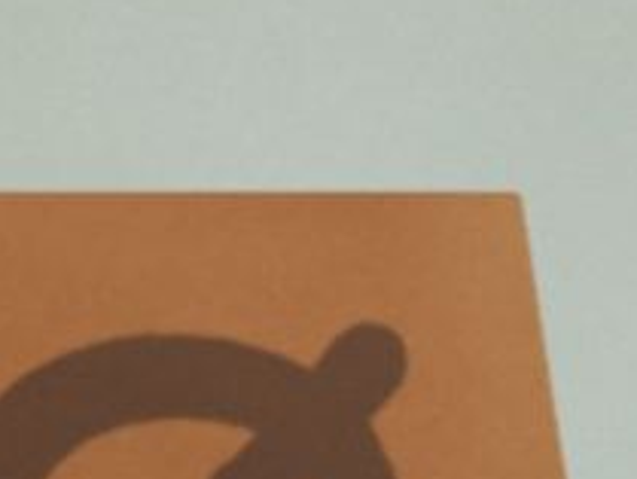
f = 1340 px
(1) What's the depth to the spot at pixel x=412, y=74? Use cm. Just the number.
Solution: 24.9
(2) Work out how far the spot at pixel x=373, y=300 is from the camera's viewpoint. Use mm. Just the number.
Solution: 100
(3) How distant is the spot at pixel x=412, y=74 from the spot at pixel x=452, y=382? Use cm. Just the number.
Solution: 15.7
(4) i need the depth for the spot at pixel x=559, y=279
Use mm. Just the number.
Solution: 242
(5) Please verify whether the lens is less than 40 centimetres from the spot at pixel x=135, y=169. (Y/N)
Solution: Y
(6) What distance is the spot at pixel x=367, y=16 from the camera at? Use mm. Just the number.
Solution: 251
